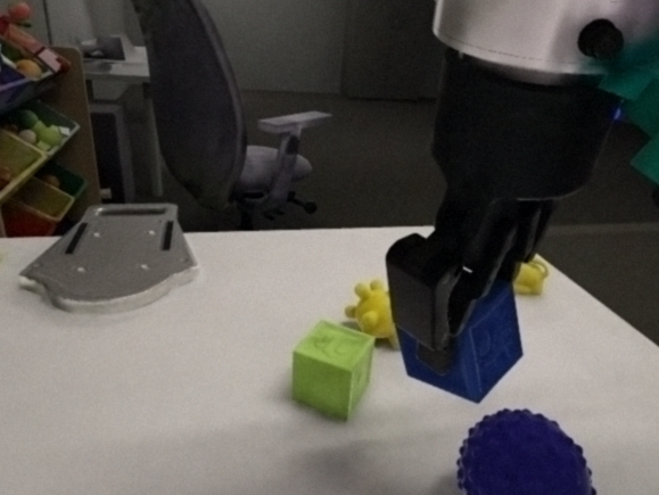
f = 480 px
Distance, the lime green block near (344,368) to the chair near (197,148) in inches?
47.5 in
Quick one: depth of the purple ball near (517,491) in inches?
11.2 in
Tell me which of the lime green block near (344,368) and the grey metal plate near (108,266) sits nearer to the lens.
The lime green block
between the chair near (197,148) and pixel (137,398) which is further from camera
The chair near (197,148)
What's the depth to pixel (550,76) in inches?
6.7 in
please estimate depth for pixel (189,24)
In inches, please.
50.5 in
